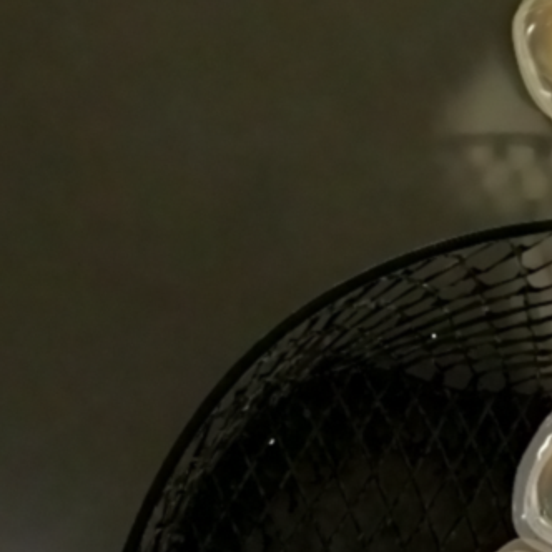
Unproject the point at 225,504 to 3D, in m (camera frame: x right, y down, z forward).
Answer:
(-0.012, 0.057, 0.321)

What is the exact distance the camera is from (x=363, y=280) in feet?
0.740

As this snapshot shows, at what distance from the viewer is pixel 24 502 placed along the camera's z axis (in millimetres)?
318

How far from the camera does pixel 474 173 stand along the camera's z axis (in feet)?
1.139

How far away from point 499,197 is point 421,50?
1.80 inches

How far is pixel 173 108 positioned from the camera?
33.3cm

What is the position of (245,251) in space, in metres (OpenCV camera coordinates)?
(-0.008, -0.006, 0.334)

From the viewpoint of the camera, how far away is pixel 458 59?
34.9 centimetres

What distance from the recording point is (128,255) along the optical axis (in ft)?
1.076

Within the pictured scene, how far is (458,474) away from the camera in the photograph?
0.340 m

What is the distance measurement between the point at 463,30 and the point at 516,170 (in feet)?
0.136

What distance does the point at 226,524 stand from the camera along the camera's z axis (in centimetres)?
32.5

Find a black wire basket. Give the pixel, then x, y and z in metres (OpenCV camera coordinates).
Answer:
(338, 374), at (0.016, 0.025, 0.331)
